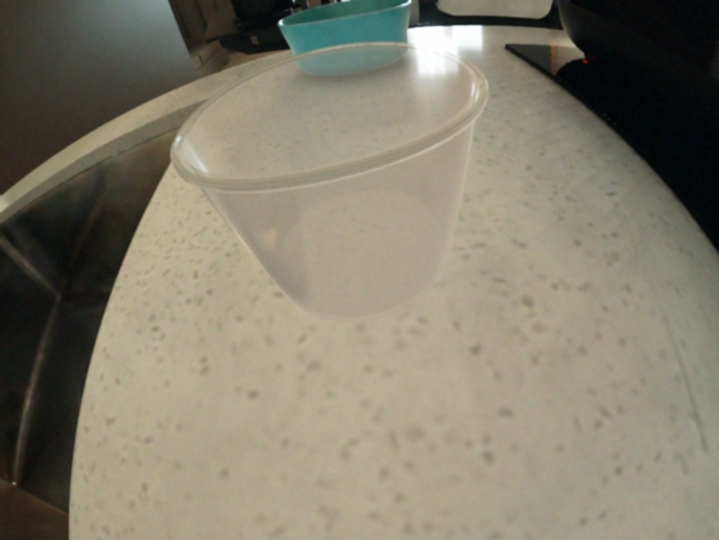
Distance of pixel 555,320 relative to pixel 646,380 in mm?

37mm.

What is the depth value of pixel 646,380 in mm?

70mm.

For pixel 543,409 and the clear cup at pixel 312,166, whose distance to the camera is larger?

The clear cup at pixel 312,166.

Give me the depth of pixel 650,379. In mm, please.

69mm.

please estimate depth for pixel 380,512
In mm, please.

66mm.

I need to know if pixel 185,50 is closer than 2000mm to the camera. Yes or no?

Yes.

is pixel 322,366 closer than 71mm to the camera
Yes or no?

No.

